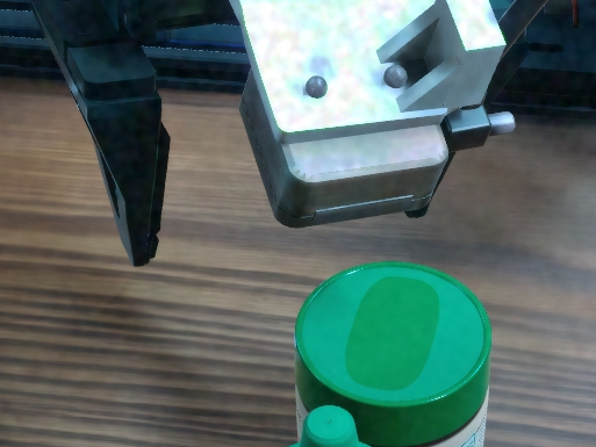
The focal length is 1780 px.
Question: Between pixel x=142, y=101 and pixel x=4, y=204, how much farther out is the latter?
Answer: About 30.1 centimeters

Question: Between pixel x=365, y=439 and pixel x=169, y=431, how much farther out is the latter?
Answer: About 9.1 centimeters

Question: So how far away from us is pixel x=150, y=5 in this picture?
Answer: About 45.4 centimeters

Question: depth of pixel x=371, y=50
Answer: About 43.5 centimeters

Question: Check whether the distance from the camera to pixel x=166, y=160 is below 30 centimeters. (yes/no)
Answer: No

